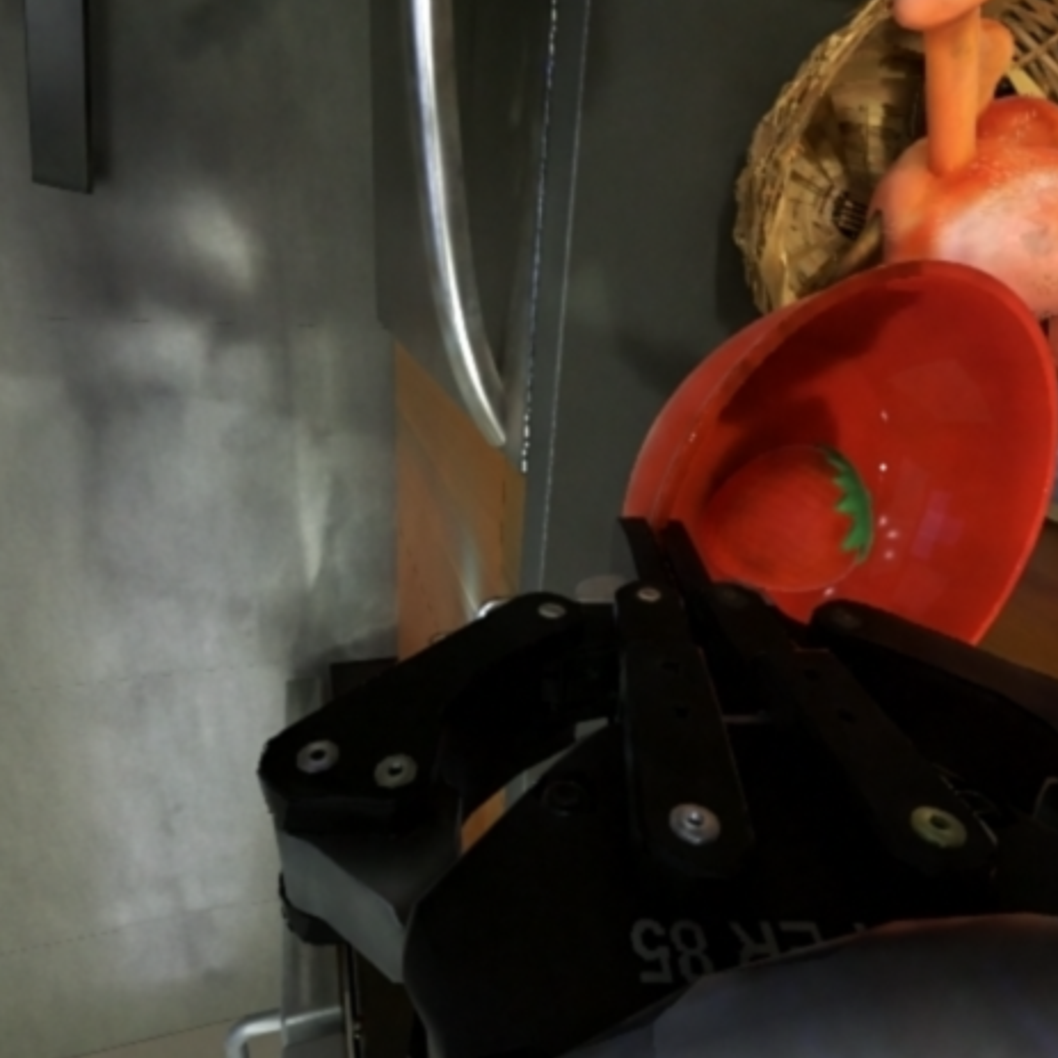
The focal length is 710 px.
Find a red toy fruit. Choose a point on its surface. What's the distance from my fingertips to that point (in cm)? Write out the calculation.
Where the fingertips would meet: pixel (643, 558), depth ~ 17.2 cm
Red toy fruit: pixel (805, 499), depth ~ 18.7 cm
Ahead = object depth - fingertip depth = 18.7 - 17.2 = 1.5 cm
Right of the fingertips ~ 4.6 cm
Down from the fingertips ~ -1.6 cm
Straight-line distance = sqrt(ahead**2 + right**2 + down**2) = sqrt(1.5**2 + 4.6**2 + (-1.6)**2) = 5.1 cm
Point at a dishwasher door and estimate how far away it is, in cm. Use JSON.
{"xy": [487, 67], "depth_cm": 40.3}
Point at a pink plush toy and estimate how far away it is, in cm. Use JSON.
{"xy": [1011, 215], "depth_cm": 26.1}
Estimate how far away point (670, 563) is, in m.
0.147
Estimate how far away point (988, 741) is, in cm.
10.4
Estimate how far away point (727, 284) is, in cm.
34.1
